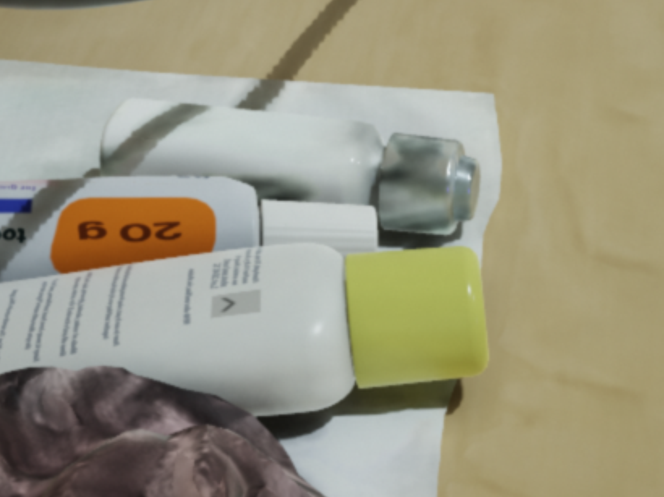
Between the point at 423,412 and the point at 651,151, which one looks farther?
the point at 651,151

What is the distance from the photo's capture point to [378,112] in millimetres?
511

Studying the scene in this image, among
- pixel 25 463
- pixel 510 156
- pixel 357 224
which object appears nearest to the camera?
pixel 25 463

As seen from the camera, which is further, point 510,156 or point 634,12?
point 634,12

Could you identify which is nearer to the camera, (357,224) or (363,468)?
(363,468)

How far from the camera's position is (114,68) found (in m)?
0.540

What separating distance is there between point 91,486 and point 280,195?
12.5cm

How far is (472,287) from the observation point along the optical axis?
391mm

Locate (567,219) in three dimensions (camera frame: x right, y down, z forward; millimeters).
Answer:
(51, -6, 470)

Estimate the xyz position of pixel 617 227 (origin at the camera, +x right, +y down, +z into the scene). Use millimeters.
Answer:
(61, -5, 467)

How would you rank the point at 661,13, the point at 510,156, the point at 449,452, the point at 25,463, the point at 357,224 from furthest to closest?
the point at 661,13 > the point at 510,156 > the point at 357,224 > the point at 449,452 > the point at 25,463

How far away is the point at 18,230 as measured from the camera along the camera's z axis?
432 mm

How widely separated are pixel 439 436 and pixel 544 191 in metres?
0.102

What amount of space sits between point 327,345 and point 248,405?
1.8cm

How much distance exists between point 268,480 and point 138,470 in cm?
2.2

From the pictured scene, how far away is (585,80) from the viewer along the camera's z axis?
0.531 metres

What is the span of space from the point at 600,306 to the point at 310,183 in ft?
0.212

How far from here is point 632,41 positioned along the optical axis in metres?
0.550

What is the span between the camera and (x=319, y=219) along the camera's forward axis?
0.433 m

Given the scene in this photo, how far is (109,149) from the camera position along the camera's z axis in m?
0.458

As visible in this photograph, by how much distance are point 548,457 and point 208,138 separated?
107 mm

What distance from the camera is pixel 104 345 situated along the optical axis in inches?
15.38

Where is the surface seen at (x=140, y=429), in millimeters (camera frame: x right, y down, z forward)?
(-32, 30, 356)
